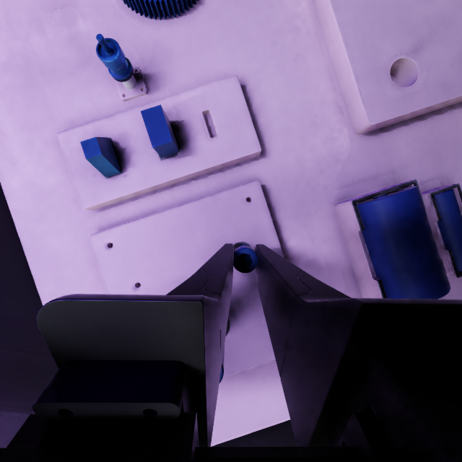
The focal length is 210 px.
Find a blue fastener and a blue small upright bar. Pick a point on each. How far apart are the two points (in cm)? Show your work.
Blue fastener: at (242, 260), depth ≈ 10.4 cm
Blue small upright bar: at (105, 152), depth ≈ 11.4 cm
Gap in the image plane ≈ 9.5 cm
Depth gap = 11.4 - 10.4 = 1.0 cm
Distance = √(gap in the image plane² + depth gap²) = √(9.5² + 1.0²) = 9.6 cm
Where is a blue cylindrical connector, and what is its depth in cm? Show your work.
Location: (116, 60)
Edges: (103, 63), (122, 50)
Size in pixels = √((122 - 103)² + (63 - 50)²) = 23 px
Real size ≈ 1.2 cm
Distance = focal length × real size / size in pixels = 210 × 1.2 / 23 = 11.0 cm
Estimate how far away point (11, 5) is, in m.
0.13
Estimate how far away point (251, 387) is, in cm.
13.7
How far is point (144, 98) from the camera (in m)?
0.13
